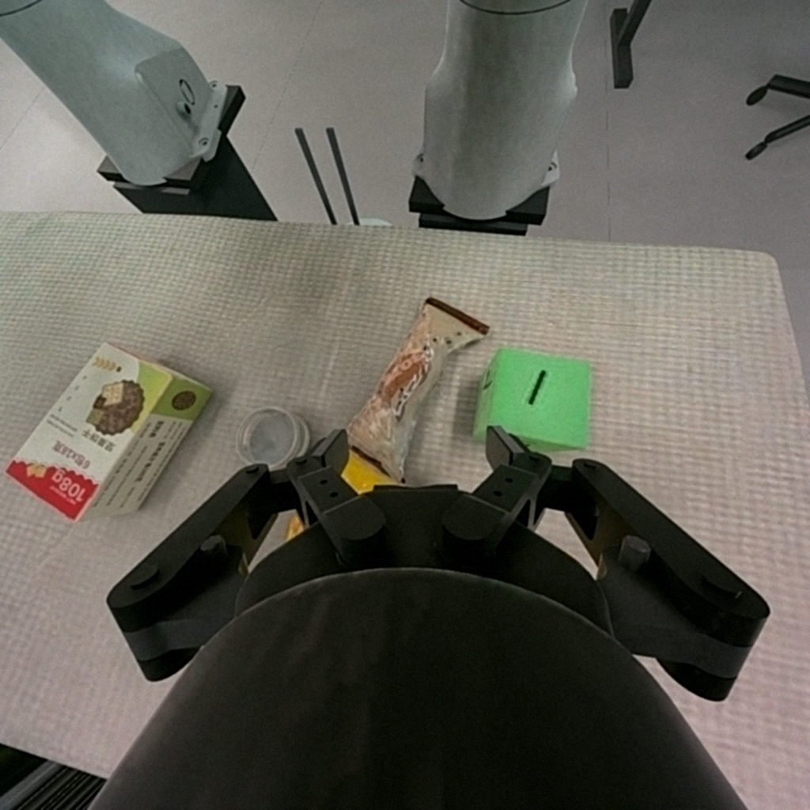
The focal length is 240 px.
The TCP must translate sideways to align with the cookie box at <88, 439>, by 31.1cm to the left.
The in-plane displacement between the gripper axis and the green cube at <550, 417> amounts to 10.0cm to the right and 0.4cm up.
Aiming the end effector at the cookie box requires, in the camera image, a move down.
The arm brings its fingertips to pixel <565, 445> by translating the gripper 10.9cm to the right, 1.5cm down and 2.4cm forward.
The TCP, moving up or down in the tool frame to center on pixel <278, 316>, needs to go 8.5cm up.
